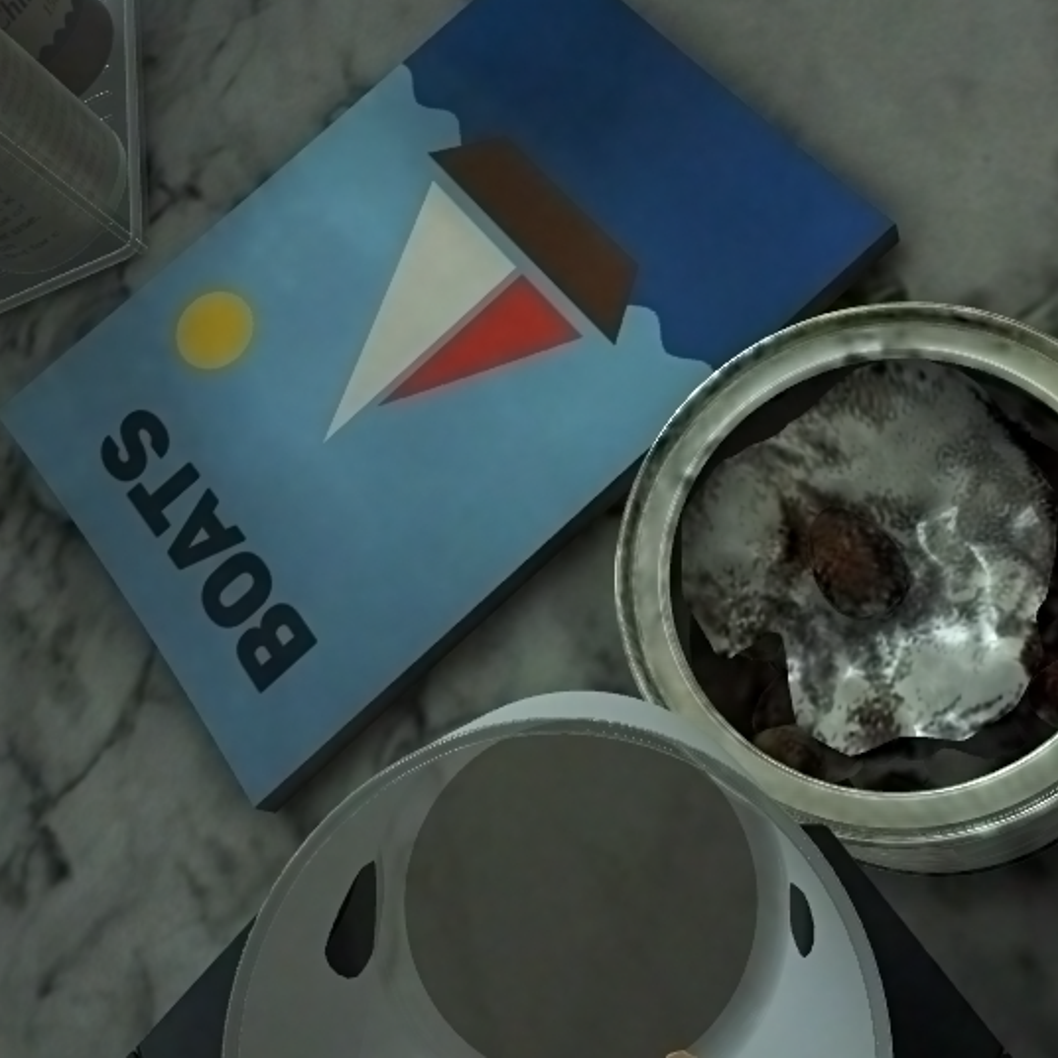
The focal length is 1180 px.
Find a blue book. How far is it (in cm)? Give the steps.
Location: (304, 406)
Opposite edges: (136, 612), (717, 80)
Size in the image = sqrt((717 - 136)^2 + (612 - 80)^2) = 788 px
Real size: about 19.0 cm
Distance = focal length * real size / size in the image = 1180 * 19.0 / 788 = 28.5 cm
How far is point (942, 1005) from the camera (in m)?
0.099
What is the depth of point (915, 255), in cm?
26.4
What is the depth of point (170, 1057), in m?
0.094
